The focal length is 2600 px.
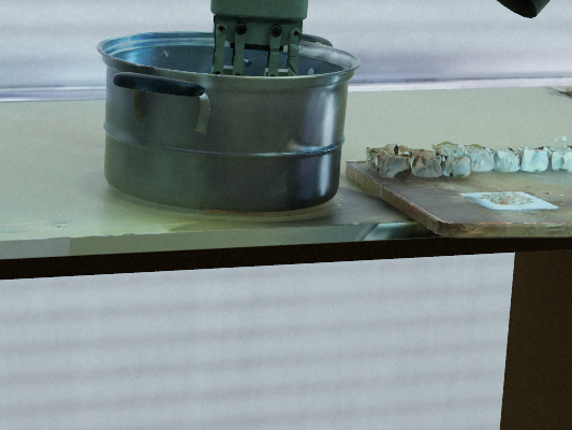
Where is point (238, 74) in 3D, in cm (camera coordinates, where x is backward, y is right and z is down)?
(-258.0, -4.7, -13.9)

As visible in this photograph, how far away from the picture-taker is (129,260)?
2.635m

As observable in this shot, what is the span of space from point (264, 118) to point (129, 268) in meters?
0.248

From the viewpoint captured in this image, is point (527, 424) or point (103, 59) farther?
point (527, 424)

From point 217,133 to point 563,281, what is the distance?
0.909 m

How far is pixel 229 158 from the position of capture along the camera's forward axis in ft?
8.182

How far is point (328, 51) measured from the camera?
8.754 feet

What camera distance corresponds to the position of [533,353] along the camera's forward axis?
334.9cm

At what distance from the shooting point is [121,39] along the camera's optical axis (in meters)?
2.651

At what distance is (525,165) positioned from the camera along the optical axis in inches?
108.63

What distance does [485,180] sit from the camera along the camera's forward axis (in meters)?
2.702

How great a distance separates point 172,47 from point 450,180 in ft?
1.044

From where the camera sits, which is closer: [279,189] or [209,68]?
[279,189]

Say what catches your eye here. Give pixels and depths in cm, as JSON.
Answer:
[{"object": "dumpling wrapper", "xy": [497, 201], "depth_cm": 258.4}]

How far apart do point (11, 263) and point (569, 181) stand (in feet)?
1.948

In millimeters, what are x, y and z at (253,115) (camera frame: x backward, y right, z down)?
(-2487, -31, -95)

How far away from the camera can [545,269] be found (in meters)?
3.317
